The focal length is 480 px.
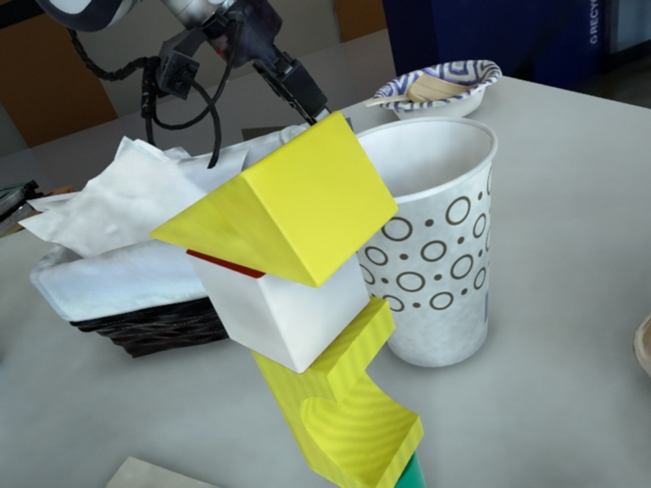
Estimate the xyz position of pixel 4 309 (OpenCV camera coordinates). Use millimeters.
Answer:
(-310, 63, 465)

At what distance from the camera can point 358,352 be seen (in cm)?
12.4

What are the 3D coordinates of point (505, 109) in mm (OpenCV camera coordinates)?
(201, -150, 537)

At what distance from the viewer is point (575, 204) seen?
35.3 centimetres

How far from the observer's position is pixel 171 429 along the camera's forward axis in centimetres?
27.8

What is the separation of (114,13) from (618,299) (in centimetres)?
48.8

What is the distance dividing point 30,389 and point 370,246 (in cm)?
28.7

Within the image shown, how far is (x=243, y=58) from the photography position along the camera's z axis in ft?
1.61

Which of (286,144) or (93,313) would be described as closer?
(286,144)

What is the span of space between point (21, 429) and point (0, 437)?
1.4 cm

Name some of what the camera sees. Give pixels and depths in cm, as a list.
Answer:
- black basket (183,332): 32.5 cm
- yellow block (258,213): 9.0 cm
- white cube (242,296): 11.3 cm

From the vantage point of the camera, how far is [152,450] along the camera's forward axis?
270mm

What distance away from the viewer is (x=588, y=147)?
1.366 feet

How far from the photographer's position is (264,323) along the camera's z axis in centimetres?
11.3

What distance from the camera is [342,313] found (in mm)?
125

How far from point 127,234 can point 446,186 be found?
260 millimetres

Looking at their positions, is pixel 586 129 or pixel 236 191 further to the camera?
pixel 586 129

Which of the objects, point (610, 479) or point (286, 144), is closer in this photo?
point (286, 144)
